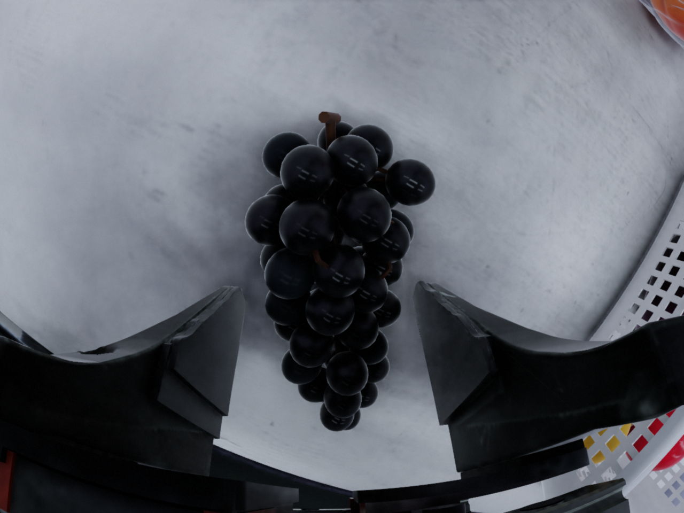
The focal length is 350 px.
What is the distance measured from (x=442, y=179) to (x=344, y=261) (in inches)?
3.06

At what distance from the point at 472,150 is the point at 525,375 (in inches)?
4.43

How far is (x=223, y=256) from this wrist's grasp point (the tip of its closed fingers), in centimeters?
5.4

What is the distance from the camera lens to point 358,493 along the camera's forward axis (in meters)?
0.06

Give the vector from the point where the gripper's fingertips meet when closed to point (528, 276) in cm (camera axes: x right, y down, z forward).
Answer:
(10.7, 0.0, 2.9)

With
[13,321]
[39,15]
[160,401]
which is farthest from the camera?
[13,321]

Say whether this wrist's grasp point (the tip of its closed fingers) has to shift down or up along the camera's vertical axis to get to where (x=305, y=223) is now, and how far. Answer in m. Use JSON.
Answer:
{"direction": "up", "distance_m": 0.020}

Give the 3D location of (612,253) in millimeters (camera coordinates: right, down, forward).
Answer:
(166, -2, 168)

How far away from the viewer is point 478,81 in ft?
0.45

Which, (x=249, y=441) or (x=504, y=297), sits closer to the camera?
(x=504, y=297)

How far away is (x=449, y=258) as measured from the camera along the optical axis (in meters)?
0.16

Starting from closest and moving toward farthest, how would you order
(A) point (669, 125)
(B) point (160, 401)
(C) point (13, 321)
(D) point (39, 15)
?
(B) point (160, 401), (D) point (39, 15), (A) point (669, 125), (C) point (13, 321)

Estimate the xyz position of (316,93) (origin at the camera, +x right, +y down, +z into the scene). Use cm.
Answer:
(-1.1, -7.0, 13.7)

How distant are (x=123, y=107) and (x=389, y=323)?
15.7 centimetres

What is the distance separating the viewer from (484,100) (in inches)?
5.53

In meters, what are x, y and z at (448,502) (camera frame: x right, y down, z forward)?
(0.023, 0.054, 0.060)

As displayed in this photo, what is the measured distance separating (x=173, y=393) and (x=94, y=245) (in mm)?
119

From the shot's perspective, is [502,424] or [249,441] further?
[249,441]

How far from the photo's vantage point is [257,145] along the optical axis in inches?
5.63

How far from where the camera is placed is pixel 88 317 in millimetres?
164

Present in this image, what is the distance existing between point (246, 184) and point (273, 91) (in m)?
0.04

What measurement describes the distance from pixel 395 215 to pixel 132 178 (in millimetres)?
123

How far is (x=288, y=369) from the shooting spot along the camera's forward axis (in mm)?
131

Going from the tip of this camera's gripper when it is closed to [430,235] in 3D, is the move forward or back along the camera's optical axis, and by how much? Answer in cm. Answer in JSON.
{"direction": "forward", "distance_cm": 1.9}

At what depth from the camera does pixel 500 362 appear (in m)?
0.08

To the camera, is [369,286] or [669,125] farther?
[669,125]

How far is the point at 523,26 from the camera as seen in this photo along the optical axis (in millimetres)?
128
